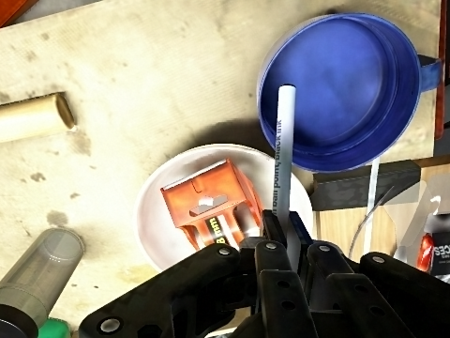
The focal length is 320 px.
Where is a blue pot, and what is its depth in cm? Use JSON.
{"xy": [363, 61], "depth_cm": 24.6}
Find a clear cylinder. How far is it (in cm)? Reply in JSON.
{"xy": [52, 274], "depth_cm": 26.7}
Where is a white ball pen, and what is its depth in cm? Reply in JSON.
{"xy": [285, 112], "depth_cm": 15.8}
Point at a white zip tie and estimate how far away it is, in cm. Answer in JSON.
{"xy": [370, 192], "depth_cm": 27.7}
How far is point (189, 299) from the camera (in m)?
0.097
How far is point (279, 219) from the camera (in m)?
0.155
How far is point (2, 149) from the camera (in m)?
0.278
